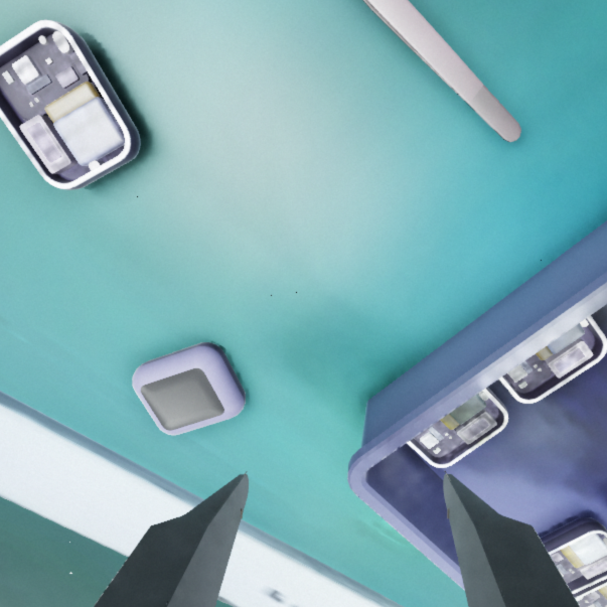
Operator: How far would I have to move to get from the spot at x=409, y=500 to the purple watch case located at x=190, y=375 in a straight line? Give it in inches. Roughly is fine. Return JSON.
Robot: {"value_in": 4}
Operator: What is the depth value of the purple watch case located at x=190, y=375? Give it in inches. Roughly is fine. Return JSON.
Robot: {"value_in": 7}
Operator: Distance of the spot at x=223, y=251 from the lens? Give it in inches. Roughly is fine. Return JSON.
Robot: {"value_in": 7}
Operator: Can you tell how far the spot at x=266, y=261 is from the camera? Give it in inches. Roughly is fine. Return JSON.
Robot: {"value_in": 7}
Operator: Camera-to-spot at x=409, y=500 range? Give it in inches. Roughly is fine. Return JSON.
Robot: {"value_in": 6}
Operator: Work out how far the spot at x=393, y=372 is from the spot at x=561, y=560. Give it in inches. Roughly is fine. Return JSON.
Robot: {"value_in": 6}
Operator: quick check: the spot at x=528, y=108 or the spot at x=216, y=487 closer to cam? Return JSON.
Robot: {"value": "spot at x=528, y=108"}
